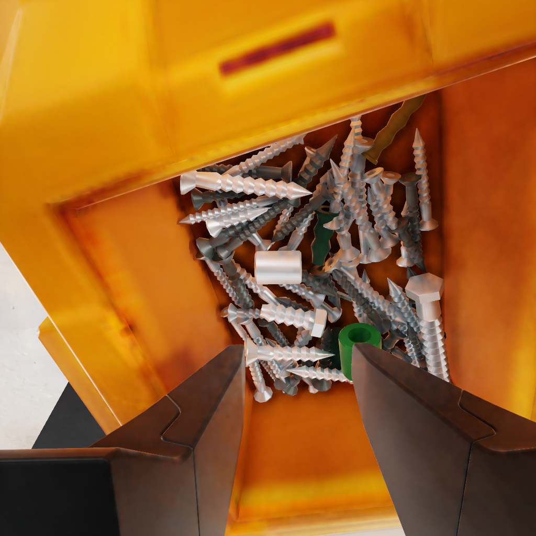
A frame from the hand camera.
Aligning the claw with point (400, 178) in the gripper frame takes 33 mm right and 49 mm up.
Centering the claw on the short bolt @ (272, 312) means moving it 6 mm left and 3 mm up.
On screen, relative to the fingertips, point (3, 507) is lower.
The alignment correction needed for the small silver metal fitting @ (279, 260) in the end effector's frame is 4 mm left and 23 mm up.
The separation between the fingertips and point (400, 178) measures 64 mm.
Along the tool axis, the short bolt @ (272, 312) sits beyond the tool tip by 29 mm.
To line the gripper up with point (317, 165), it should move 7 mm right and 53 mm up.
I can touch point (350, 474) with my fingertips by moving 22 mm right, 54 mm down and 16 mm forward.
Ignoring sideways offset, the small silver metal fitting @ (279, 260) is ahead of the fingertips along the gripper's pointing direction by 22 mm.
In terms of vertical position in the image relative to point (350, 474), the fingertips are further up.
